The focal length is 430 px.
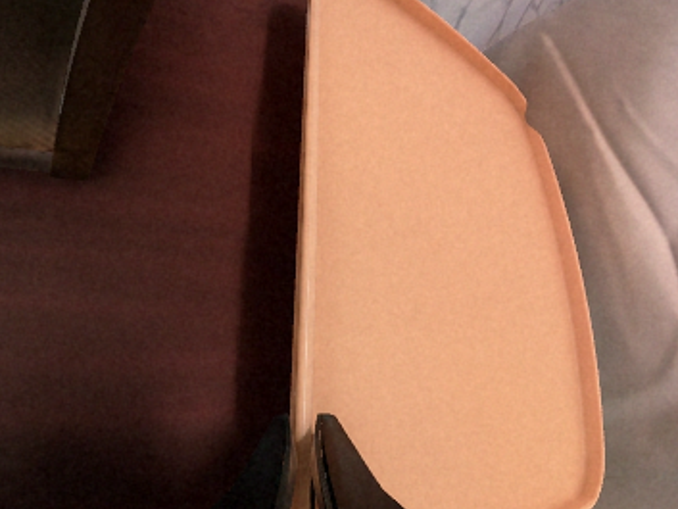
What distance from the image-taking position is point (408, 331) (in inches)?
5.48

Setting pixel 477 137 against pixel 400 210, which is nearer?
pixel 400 210

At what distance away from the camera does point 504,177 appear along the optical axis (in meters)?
0.240

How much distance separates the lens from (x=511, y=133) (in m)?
0.282

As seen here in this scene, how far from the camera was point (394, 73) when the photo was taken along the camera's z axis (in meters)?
0.197

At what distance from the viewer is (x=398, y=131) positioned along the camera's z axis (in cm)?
17.8

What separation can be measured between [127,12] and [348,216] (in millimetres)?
91

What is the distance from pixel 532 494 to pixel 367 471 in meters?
0.146

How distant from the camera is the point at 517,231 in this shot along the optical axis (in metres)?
0.226

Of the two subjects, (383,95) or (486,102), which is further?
(486,102)

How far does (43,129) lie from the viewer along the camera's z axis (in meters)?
0.101

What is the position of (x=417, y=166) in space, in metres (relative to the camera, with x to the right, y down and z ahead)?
(0.034, -0.037, 0.178)

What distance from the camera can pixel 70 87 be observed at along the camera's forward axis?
8.1 centimetres

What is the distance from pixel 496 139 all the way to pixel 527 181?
3.7 centimetres

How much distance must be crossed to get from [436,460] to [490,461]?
0.115ft

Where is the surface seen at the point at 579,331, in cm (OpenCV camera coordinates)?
(14.9, 4.8, 23.3)

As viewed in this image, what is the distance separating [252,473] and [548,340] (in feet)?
0.638

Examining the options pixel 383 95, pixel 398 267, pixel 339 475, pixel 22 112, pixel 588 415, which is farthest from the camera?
pixel 588 415

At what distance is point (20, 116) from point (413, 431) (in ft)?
0.510

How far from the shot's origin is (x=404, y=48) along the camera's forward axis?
0.217 meters

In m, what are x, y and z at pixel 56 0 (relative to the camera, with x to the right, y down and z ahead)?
(-0.106, -0.097, 0.117)

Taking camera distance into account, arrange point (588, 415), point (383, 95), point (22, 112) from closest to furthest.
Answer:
1. point (22, 112)
2. point (383, 95)
3. point (588, 415)

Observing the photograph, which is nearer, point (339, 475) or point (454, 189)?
point (339, 475)
